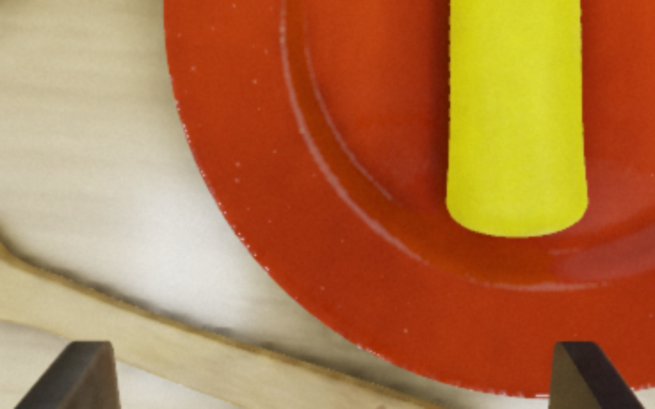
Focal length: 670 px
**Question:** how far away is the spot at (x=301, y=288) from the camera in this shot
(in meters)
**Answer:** 0.226 m

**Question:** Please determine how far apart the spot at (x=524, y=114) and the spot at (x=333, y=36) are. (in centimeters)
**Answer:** 7.8 cm

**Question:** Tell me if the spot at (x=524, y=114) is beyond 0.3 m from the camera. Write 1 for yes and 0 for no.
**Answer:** 0

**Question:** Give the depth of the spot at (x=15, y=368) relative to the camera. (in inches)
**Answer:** 10.3 in

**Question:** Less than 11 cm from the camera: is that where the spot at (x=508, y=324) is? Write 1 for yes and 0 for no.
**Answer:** 0

